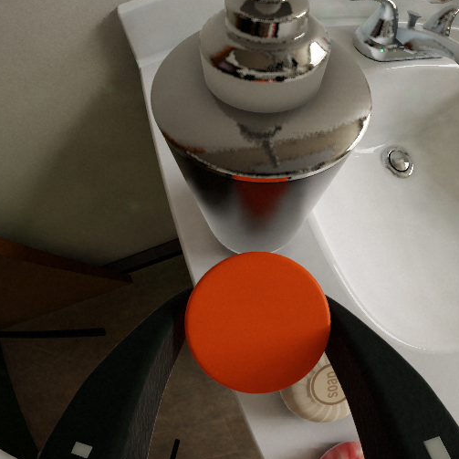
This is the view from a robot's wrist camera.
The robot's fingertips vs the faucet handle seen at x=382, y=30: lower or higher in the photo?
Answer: The robot's fingertips are lower in the photo.
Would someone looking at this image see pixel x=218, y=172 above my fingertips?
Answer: Yes.
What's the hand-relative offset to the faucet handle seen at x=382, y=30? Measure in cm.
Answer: It needs 13.1 cm to the right, 20.0 cm up and 15.1 cm forward.
